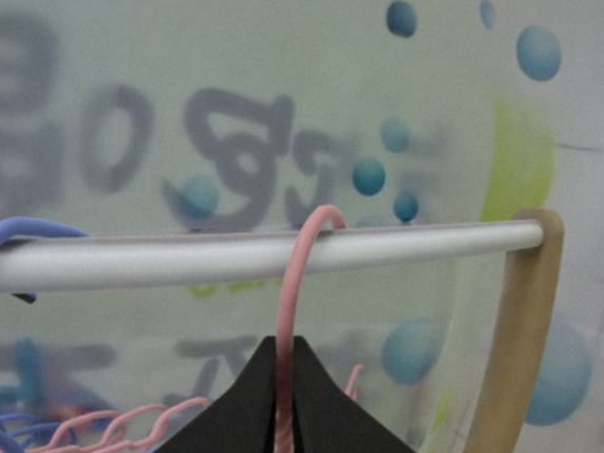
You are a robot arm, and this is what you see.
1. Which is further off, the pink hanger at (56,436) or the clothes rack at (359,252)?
the pink hanger
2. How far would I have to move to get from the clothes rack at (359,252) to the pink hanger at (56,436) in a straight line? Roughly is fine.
8 inches
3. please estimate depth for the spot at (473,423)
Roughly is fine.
7 inches
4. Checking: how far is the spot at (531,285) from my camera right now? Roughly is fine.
7 inches
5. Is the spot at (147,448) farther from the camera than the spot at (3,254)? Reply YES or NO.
YES
